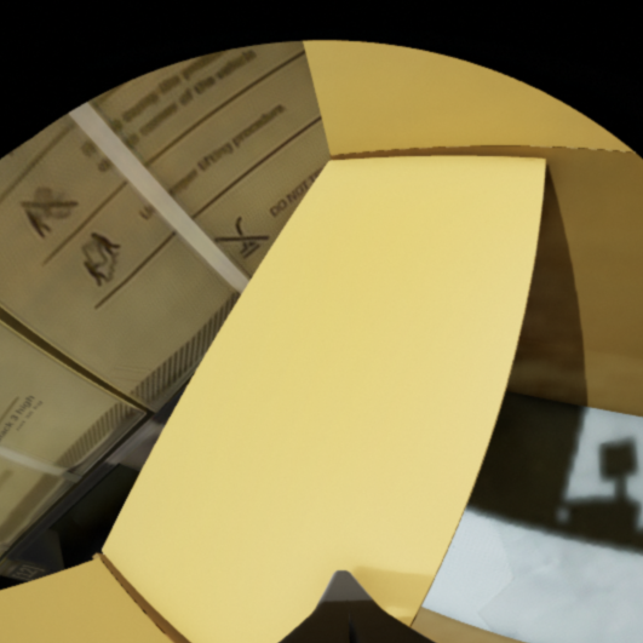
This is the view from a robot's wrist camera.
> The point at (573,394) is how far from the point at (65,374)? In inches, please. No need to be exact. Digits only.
21
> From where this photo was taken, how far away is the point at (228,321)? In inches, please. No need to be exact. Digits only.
8
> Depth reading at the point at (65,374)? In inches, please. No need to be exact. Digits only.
14
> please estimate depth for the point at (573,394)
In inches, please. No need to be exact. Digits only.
14
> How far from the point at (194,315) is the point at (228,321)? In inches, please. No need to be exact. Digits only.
9
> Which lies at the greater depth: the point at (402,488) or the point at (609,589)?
point at (609,589)
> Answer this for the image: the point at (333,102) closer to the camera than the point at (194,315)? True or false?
True.
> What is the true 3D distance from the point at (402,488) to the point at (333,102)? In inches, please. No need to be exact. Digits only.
8
